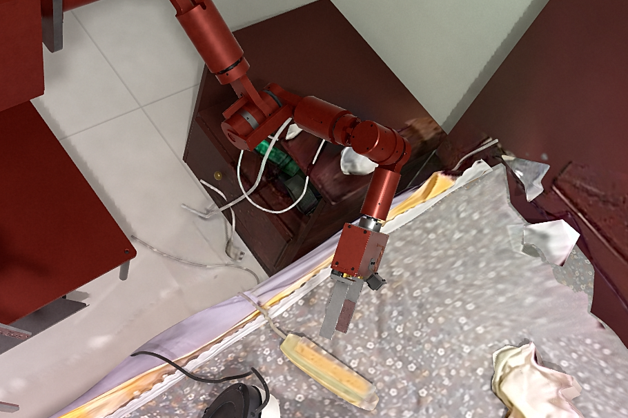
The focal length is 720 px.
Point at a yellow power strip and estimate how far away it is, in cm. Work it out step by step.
Location: (290, 347)
Edges: (284, 340), (376, 404)
Apparent size = sqrt((376 - 284)^2 + (404 - 340)^2) = 112 px
Actual size ≈ 19.9 cm
Depth = focal length * actual size / apparent size = 720 * 19.9 / 112 = 127.9 cm
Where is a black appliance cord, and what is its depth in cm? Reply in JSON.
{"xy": [234, 377], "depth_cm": 121.5}
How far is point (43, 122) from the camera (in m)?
1.72
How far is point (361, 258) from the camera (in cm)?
109.2
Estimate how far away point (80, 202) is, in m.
1.64
